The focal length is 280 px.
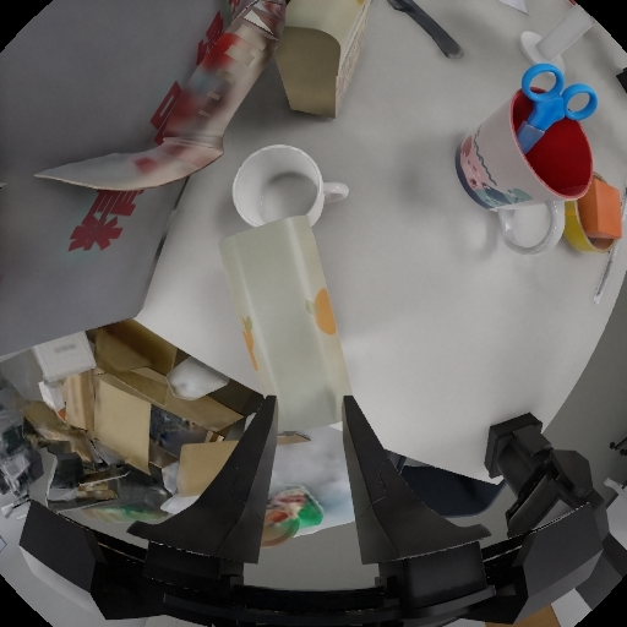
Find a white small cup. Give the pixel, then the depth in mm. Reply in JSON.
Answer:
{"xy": [262, 178], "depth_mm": 202}

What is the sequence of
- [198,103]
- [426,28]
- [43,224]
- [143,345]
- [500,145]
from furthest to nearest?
1. [143,345]
2. [426,28]
3. [500,145]
4. [198,103]
5. [43,224]

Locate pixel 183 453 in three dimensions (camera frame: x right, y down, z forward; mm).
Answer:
(-410, 441, 742)

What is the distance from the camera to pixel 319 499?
618mm

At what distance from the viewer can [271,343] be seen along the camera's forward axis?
0.418 feet

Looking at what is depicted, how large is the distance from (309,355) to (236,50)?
15.4 cm

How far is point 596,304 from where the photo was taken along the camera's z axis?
21.1cm

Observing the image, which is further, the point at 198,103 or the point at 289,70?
the point at 289,70

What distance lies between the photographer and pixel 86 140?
0.198 feet

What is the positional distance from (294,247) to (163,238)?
17.6 centimetres

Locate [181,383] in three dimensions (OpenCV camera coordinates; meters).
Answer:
(-0.302, 0.162, 0.583)

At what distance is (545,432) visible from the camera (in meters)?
1.156

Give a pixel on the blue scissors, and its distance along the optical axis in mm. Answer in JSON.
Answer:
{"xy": [541, 118], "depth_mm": 113}

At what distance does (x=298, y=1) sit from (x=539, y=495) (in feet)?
1.239

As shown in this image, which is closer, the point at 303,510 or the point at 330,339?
the point at 330,339

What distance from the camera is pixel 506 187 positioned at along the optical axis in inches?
6.00

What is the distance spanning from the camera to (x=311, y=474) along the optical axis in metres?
0.618

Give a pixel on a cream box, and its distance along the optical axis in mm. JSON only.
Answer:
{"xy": [288, 330], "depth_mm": 125}

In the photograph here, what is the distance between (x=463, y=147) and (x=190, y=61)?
0.207m

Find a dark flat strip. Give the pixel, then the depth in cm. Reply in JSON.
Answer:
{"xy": [429, 23], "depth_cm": 16.4}

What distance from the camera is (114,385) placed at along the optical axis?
751mm
